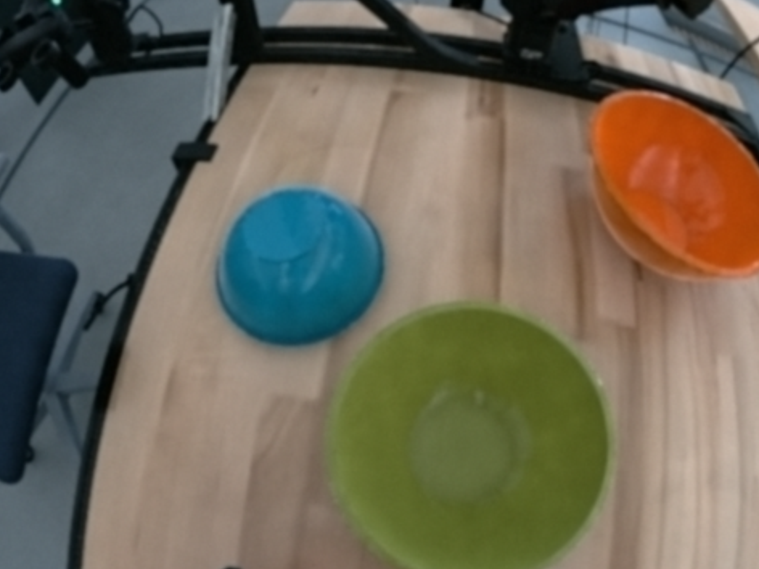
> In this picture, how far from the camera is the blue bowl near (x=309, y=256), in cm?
32.3 cm.
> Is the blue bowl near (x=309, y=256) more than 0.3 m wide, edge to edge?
No.
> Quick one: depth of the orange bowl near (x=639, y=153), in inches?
17.2 in.
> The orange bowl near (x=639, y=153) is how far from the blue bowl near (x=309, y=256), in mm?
371 mm.
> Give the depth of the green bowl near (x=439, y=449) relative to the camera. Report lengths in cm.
33.3 cm.
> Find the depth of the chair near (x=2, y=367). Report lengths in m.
0.614 m.
